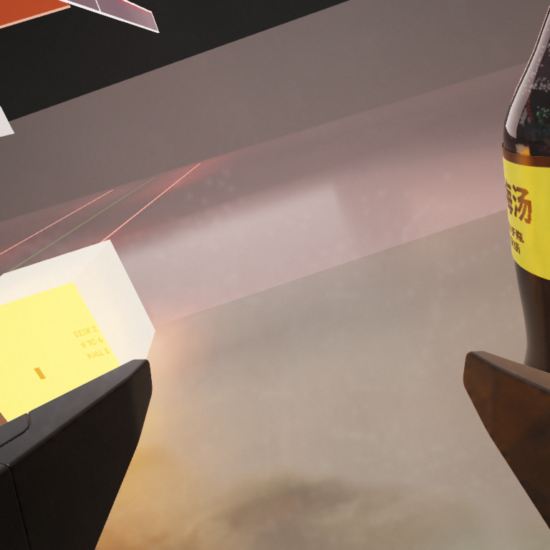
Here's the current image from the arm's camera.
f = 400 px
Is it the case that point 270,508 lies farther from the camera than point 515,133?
yes
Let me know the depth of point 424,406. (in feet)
about 4.3 feet
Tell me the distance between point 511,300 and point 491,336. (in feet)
about 0.9 feet
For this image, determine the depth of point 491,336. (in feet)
about 5.0 feet
